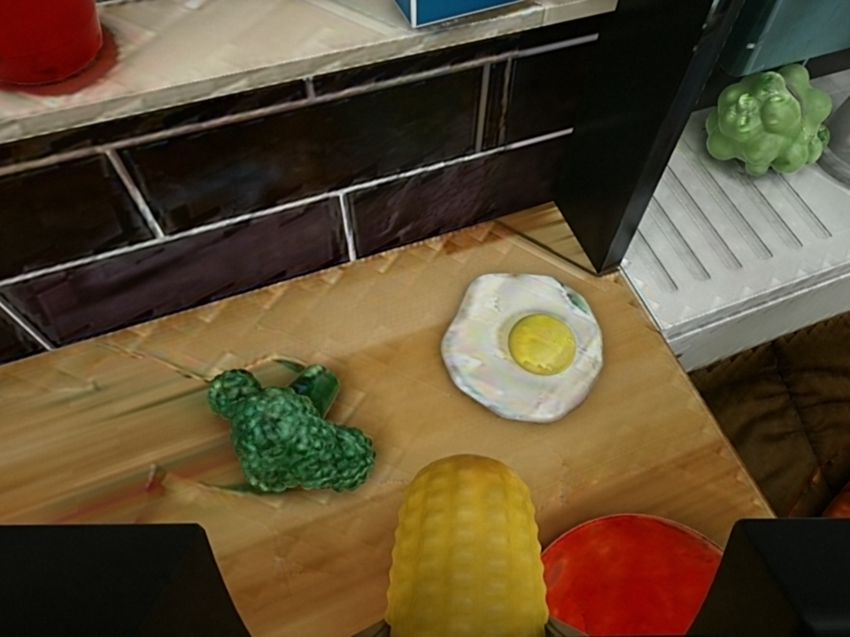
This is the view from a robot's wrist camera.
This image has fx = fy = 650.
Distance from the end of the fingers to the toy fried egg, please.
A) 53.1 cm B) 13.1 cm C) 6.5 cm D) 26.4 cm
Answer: B
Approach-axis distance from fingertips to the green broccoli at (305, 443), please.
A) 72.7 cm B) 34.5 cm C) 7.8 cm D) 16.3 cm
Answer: C
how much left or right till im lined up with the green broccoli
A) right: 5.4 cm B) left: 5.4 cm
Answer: B
